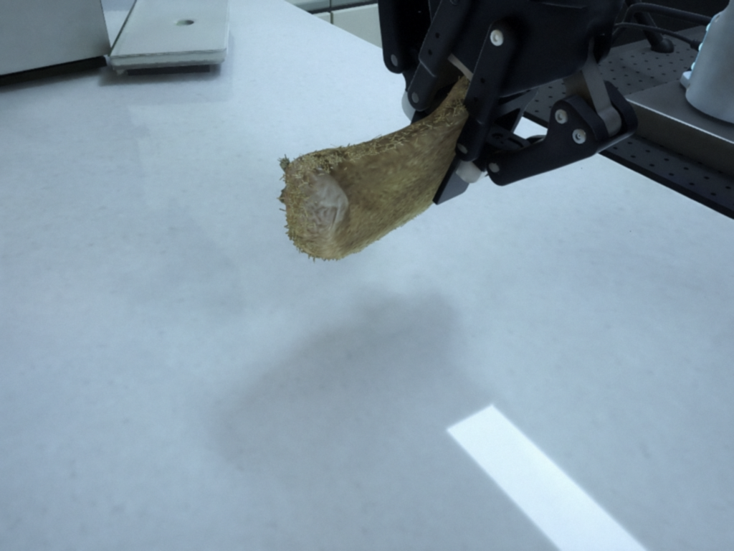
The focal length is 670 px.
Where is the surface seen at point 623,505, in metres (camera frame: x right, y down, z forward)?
(0.095, 0.085, 0.246)

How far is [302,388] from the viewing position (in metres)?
0.293

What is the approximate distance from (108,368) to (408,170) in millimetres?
161

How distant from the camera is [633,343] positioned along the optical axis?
0.317 metres

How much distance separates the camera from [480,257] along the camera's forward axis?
37.4 centimetres

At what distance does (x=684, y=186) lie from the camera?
0.691 metres

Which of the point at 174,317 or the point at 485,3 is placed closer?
the point at 485,3

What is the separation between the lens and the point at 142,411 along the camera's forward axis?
0.282 metres

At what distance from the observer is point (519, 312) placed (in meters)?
0.335

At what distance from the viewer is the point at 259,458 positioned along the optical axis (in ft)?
0.860

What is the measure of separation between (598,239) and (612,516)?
0.188 m

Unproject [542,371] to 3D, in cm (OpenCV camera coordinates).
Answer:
(7.9, 4.3, 30.2)

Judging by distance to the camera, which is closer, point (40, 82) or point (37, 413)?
point (37, 413)

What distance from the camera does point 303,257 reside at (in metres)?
0.373

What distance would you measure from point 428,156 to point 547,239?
13.3 cm

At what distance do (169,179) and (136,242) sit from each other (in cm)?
7.6

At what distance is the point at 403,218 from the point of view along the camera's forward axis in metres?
0.322

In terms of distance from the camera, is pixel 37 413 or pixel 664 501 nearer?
pixel 664 501

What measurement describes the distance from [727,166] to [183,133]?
0.558 metres

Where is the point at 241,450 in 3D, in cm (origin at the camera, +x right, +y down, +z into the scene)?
(-5.0, 6.9, 26.6)

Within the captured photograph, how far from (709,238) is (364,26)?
4.450 feet

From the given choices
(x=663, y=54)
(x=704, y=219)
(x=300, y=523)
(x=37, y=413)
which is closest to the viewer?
(x=300, y=523)

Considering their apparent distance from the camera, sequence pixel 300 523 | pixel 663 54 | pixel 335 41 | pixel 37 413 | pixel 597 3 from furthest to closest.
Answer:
1. pixel 663 54
2. pixel 335 41
3. pixel 37 413
4. pixel 300 523
5. pixel 597 3
